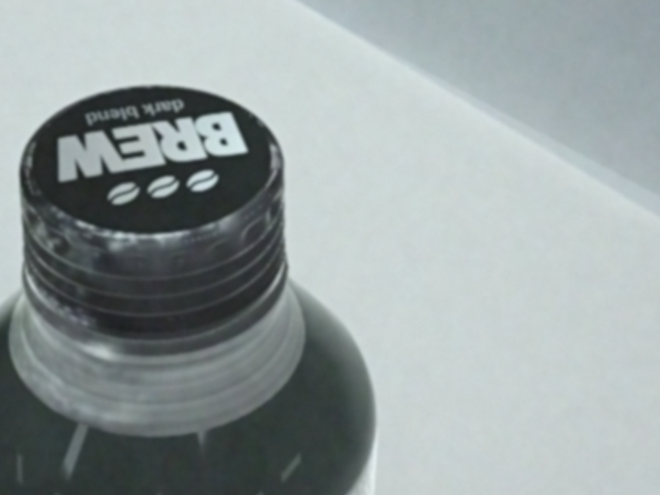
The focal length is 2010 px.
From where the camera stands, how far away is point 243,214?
0.866 ft

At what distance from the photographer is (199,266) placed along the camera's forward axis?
0.263m

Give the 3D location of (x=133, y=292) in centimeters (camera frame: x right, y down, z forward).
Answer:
(-2.6, 0.6, 26.4)

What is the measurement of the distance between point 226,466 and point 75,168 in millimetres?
46

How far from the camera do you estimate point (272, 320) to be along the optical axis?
282 millimetres

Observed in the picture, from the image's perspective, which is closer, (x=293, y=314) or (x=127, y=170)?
(x=127, y=170)

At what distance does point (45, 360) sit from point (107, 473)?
0.72 inches

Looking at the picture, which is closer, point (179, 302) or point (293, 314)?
point (179, 302)

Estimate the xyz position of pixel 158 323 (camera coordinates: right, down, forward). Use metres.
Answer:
(-0.023, 0.010, 0.267)

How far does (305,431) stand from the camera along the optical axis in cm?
28.5

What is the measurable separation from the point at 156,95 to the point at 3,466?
0.185 feet

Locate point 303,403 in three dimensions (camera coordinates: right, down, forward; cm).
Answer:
(-0.4, 2.2, 28.7)

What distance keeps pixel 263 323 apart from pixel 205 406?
0.014 metres

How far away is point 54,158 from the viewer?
10.68 inches

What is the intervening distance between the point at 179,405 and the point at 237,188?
3.2 centimetres

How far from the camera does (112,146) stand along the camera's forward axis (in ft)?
0.897

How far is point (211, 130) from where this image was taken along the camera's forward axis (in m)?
0.277

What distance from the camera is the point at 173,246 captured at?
0.260m

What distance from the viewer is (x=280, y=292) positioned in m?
0.281
